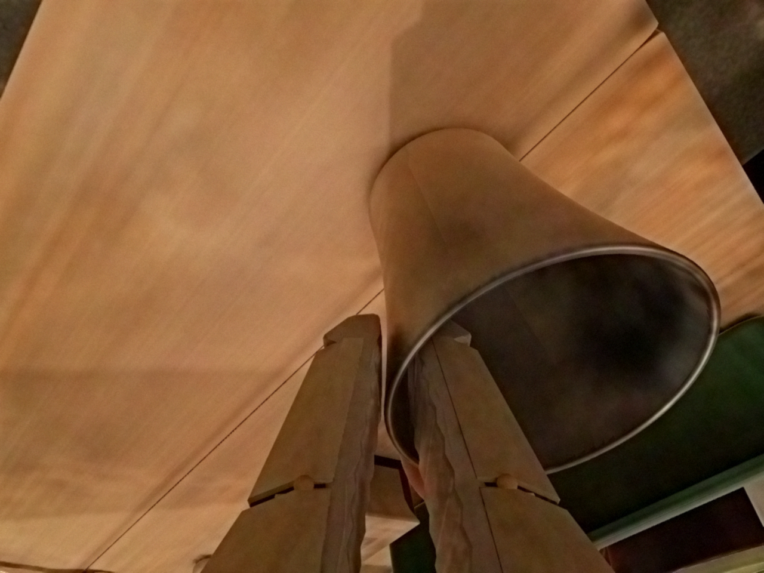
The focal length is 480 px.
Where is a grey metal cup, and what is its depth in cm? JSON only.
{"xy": [590, 283], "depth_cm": 14.3}
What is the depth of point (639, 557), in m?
0.323
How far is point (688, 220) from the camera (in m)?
0.216
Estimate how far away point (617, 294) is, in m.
0.133
